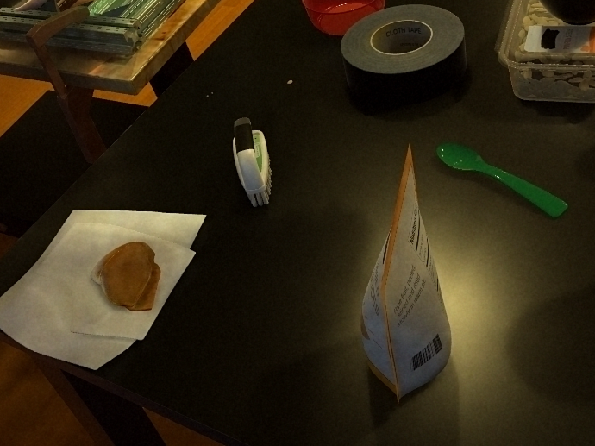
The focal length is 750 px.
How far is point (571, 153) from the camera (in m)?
0.80
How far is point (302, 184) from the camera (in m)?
0.85
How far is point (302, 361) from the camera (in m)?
0.68
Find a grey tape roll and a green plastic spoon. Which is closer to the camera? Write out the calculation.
Grey tape roll: pixel (386, 42), depth ≈ 98.4 cm
Green plastic spoon: pixel (450, 158), depth ≈ 82.6 cm
Comparison: 82.6 < 98.4
Closer: green plastic spoon
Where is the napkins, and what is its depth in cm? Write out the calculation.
Location: (63, 285)
Edge pixels: (38, 353), (162, 213)
Size in the image = √((162 − 38)² + (353 − 213)²) = 187 px
Real size ≈ 20.2 cm
Distance from the camera = focal length × real size ÷ size in the image = 750 × 20.2 ÷ 187 = 81.0 cm
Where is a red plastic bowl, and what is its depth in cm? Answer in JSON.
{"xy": [325, 2], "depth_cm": 112.2}
